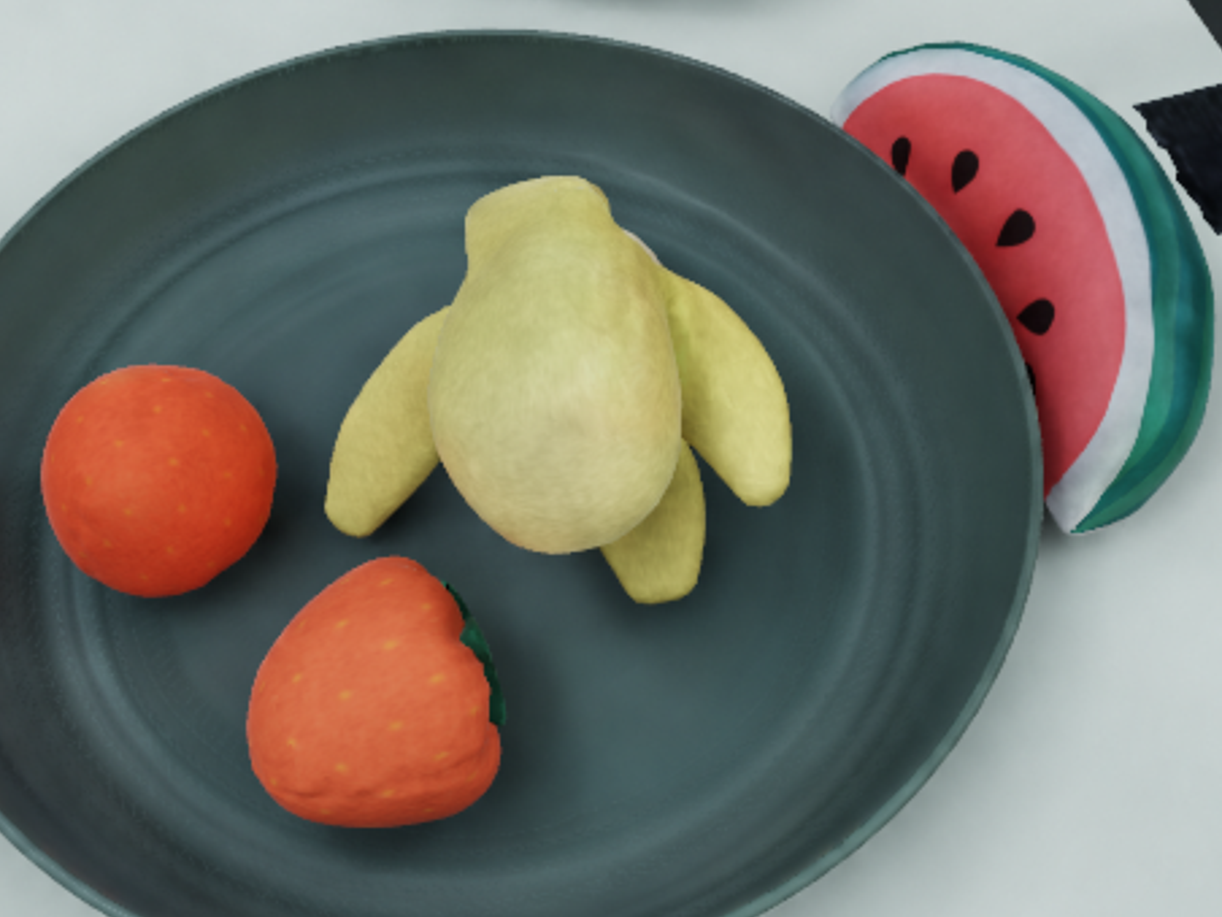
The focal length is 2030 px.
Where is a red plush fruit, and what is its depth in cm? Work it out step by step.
Location: (406, 750)
Edges: (375, 559), (375, 827)
Apparent size = 827 − 559 = 268 px
Real size ≈ 5.1 cm
Distance from the camera = focal length × real size / apparent size = 2030 × 5.1 / 268 = 38.6 cm
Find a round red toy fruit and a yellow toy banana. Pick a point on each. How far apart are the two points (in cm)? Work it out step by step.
Round red toy fruit: at (160, 526), depth ≈ 42.2 cm
Yellow toy banana: at (539, 339), depth ≈ 38.5 cm
Gap across the image ≈ 9.0 cm
Depth gap = 42.2 − 38.5 = 3.7 cm
Total distance = √(gap across the image² + depth gap²) = √(9.0² + 3.7²) = 9.7 cm
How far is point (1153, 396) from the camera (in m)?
0.446
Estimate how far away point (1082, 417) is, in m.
0.451
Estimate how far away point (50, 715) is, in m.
0.429
